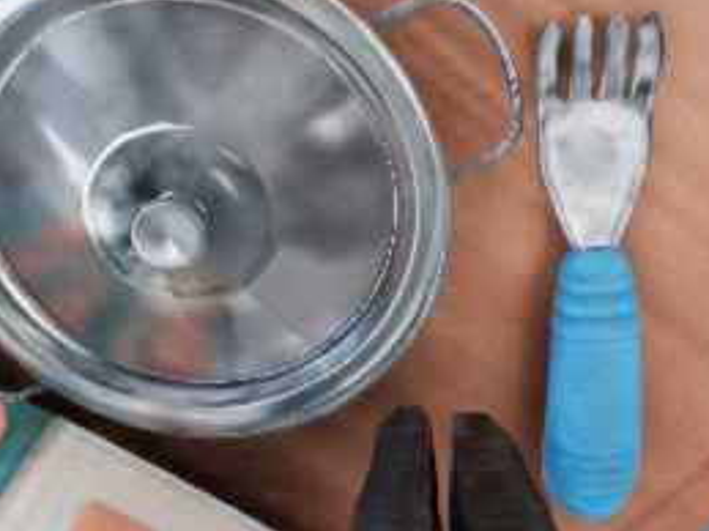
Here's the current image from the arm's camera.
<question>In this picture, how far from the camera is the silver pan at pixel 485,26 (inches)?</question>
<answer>4.7 inches</answer>
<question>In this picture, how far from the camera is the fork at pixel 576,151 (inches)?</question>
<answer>6.0 inches</answer>
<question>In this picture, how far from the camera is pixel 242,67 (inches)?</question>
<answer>4.7 inches</answer>
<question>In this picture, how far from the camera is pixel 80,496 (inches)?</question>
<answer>6.6 inches</answer>
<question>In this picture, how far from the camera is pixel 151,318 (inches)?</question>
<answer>5.6 inches</answer>
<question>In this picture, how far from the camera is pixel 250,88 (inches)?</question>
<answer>4.8 inches</answer>
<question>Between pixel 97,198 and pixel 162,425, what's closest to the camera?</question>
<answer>Pixel 97,198</answer>
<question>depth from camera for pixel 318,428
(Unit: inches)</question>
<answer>7.7 inches</answer>
